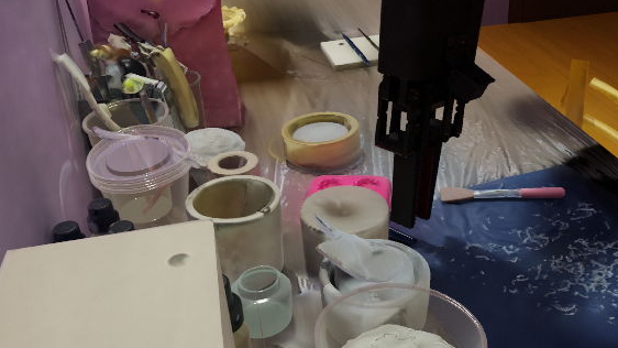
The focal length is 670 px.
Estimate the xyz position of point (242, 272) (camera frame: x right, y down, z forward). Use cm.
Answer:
(-5.5, 8.1, 55.5)

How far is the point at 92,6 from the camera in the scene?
0.781 metres

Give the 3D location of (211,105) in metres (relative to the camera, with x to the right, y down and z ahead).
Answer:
(-0.122, -0.086, 0.847)

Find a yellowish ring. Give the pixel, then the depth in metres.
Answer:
(328, 156), 0.739 metres

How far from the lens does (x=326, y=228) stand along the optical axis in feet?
1.654

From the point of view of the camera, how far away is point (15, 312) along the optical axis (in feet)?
0.933

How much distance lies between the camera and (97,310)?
0.282 metres

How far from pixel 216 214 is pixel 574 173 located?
37.9 centimetres

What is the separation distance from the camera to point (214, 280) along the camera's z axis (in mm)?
293

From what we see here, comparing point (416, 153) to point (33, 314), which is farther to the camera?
point (416, 153)

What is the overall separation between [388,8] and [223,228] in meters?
0.212

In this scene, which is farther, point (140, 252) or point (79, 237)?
point (79, 237)

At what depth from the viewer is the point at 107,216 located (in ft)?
1.778

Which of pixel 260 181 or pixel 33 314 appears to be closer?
pixel 33 314

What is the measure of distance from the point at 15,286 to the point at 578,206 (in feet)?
1.718

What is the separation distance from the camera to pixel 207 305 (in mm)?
279

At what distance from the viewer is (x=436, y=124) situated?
583 millimetres

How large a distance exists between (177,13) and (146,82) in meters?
0.204
